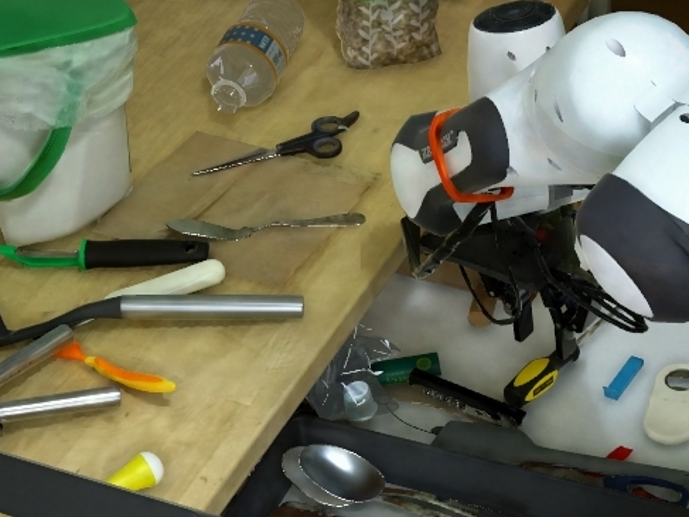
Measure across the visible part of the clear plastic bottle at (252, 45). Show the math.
True size ≈ 7.0 cm
Edges: (226, 30), (287, 66)
Size in the image = √((287 - 226)² + (66 - 30)²) = 71 px
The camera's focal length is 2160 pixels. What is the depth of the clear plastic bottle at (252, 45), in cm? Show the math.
Distance from the camera = focal length × true size / size in the image = 2160 × 7.0 / 71 = 213.0 cm
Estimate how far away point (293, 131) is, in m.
2.07
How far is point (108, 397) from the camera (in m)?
1.78
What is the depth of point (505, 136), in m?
1.52
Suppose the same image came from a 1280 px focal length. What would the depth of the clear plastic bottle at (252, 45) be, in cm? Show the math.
Distance from the camera = focal length × true size / size in the image = 1280 × 7.0 / 71 = 126.2 cm
